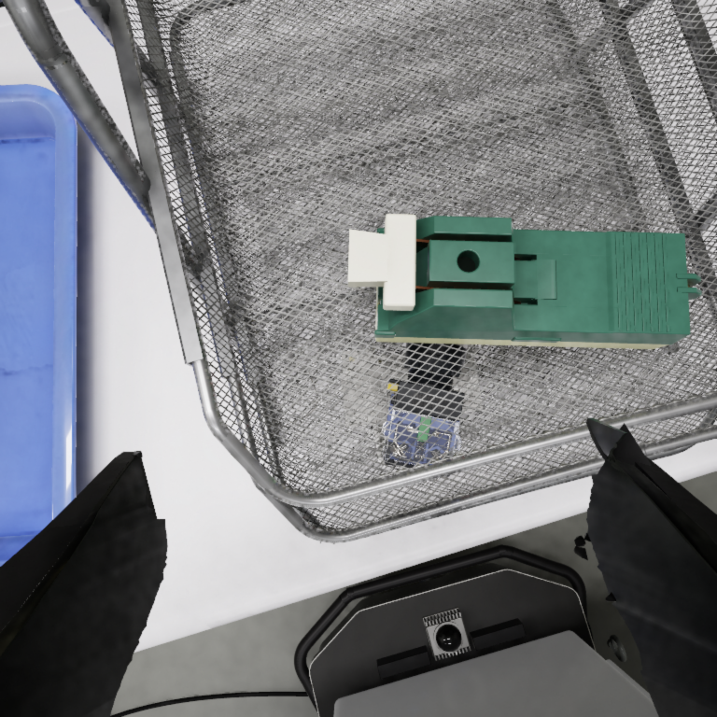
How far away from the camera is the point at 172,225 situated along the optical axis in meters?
0.201

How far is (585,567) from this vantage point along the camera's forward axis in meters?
1.094

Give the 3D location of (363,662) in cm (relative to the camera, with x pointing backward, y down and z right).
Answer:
(-93.9, 50.8, 0.9)

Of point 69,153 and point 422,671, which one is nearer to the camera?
point 69,153

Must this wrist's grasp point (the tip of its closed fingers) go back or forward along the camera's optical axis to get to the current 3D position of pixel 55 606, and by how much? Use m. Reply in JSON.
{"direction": "back", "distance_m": 0.039}

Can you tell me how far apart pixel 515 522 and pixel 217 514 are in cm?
19.8

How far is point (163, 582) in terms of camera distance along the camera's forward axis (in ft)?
1.191

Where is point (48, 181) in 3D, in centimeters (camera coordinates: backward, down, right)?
(-39.6, -12.5, -21.9)

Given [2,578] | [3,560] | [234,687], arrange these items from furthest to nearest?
1. [234,687]
2. [3,560]
3. [2,578]

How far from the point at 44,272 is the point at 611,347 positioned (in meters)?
0.360

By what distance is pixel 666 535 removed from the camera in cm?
8.3

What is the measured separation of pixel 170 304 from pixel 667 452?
1.087 feet

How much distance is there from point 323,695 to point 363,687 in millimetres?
68

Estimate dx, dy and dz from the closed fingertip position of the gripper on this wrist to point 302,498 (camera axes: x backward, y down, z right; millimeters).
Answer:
(-107, 29, -25)

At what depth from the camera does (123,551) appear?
9.1cm

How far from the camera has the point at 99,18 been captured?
0.210 m

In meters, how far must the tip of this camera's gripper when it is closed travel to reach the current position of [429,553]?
0.284

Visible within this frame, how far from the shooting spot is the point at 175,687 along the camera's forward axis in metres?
1.057

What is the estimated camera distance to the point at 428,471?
0.222 metres

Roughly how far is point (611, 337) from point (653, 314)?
1.6 centimetres

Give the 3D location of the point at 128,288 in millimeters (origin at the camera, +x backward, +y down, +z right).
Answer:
(-390, -49, -160)

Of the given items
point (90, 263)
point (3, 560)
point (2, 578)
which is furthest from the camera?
point (90, 263)

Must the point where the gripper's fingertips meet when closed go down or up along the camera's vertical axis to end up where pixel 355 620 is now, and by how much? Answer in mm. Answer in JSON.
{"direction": "down", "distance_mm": 417}

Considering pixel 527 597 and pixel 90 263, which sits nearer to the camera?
pixel 90 263

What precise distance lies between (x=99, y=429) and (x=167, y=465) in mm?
52

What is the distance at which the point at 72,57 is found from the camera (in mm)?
154

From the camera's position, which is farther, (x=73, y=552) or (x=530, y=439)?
(x=530, y=439)
